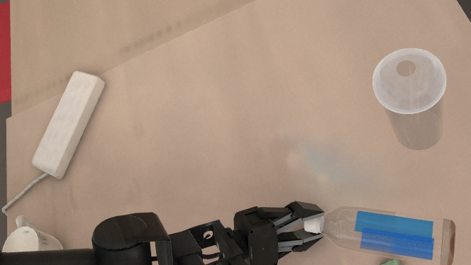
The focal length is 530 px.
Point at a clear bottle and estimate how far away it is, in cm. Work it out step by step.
Position in the image: (402, 241)
Endpoints: (318, 225), (454, 243)
Apparent span = sqrt((454 - 318)^2 + (243 - 225)^2) = 137 px
True span ≈ 18.7 cm
Depth = focal length * true span / apparent span = 530 * 18.7 / 137 = 72.3 cm
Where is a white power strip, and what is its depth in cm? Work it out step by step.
Position in the image: (58, 154)
Endpoints: (45, 172), (90, 74)
Apparent span = sqrt((90 - 45)^2 + (172 - 74)^2) = 108 px
True span ≈ 23.6 cm
Depth = focal length * true span / apparent span = 530 * 23.6 / 108 = 115.8 cm
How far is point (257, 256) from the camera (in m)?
0.780
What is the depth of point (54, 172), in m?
1.119
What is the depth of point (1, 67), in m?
1.843
